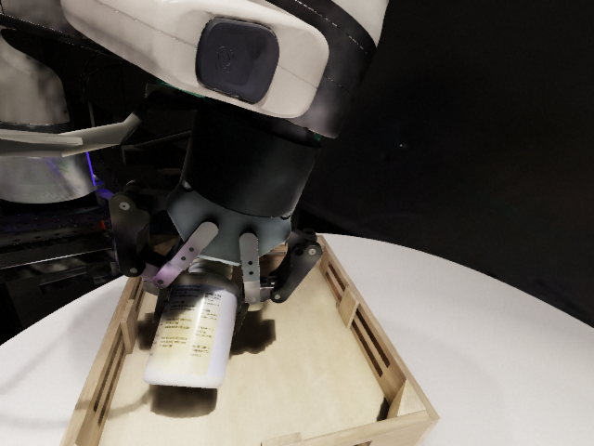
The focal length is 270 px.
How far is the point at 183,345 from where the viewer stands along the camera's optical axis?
0.177m

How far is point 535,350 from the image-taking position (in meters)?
0.383

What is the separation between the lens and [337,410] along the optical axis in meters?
0.266

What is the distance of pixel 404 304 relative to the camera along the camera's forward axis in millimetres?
426

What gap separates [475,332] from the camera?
397 mm

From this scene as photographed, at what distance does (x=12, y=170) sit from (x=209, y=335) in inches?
21.94

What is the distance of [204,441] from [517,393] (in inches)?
13.93

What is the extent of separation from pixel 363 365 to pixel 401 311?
13.0cm

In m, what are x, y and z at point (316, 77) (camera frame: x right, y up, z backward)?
(0.008, 0.060, -0.110)

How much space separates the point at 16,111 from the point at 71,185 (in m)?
0.140

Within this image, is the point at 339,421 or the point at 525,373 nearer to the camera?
the point at 339,421

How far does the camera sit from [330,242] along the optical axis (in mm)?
561

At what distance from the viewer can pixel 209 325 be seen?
0.188m

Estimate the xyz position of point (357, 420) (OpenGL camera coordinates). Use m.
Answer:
(0.060, -0.193, -0.261)

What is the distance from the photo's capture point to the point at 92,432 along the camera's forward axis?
0.661 ft

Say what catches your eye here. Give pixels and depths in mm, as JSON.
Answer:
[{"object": "white bottle", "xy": [190, 321], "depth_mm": 185}]

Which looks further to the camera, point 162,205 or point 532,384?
point 532,384

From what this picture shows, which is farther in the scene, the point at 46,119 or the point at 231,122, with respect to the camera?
the point at 46,119
